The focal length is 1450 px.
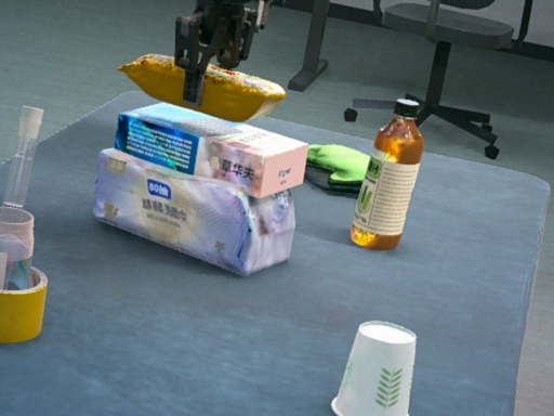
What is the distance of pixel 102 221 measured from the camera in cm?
177.8

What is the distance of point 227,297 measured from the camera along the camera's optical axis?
1.607 m

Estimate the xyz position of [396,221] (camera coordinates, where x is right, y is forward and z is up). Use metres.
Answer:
(0.152, 1.846, -0.017)

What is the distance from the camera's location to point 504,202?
86.15 inches

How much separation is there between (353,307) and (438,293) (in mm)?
144

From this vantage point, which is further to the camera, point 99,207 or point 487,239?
point 487,239

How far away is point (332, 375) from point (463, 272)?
0.432 metres

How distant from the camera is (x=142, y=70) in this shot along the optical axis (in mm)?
1677

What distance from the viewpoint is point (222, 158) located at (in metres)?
1.672

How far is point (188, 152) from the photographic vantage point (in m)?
1.695

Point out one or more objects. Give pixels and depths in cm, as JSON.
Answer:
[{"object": "clear tube", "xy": [27, 131], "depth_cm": 139.4}, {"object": "yellow snack pack", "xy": [237, 100], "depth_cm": 162.4}, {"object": "white paper cup", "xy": [384, 375], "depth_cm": 133.4}, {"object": "brown tea bottle", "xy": [396, 181], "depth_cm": 182.5}]

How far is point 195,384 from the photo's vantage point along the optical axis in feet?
4.506

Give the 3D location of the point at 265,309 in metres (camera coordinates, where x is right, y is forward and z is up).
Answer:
(-0.012, 1.592, -0.111)

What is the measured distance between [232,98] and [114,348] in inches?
13.72

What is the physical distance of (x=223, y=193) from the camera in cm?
165.2

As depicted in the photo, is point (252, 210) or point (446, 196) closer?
point (252, 210)

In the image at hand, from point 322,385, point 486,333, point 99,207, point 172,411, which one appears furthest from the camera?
point 99,207

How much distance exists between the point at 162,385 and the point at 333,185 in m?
0.750
